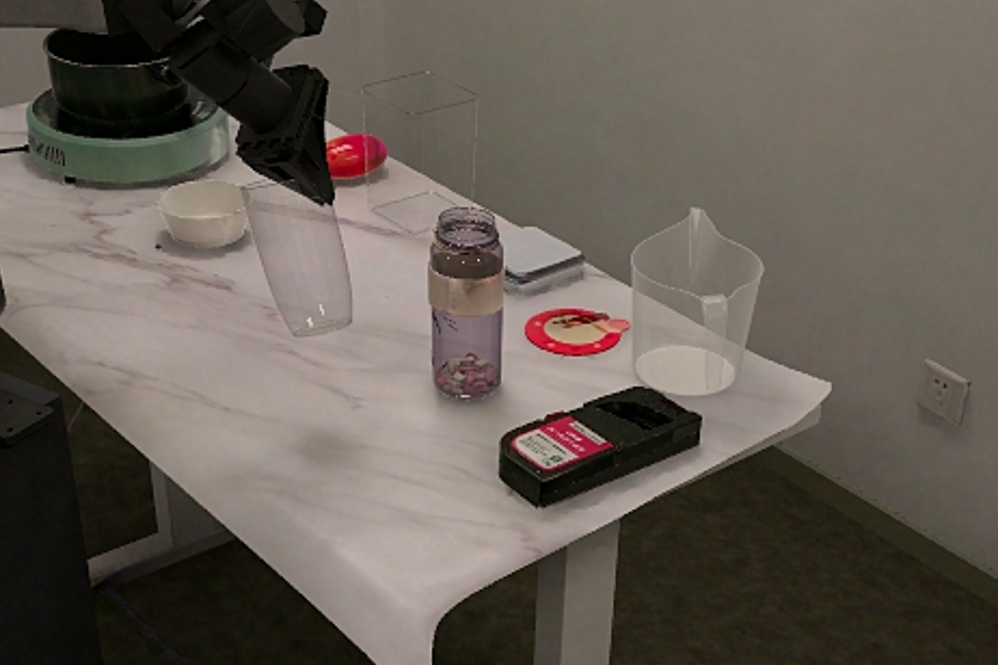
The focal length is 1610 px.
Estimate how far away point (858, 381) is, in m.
2.803
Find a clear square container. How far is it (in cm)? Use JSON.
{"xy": [400, 115], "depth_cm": 202.5}
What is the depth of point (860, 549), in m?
2.848
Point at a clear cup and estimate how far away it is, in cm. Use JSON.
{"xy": [309, 240], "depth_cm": 160.0}
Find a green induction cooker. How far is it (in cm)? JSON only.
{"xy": [180, 137], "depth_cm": 217.6}
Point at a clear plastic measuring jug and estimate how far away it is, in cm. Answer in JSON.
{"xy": [696, 320], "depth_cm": 175.8}
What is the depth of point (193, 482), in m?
1.653
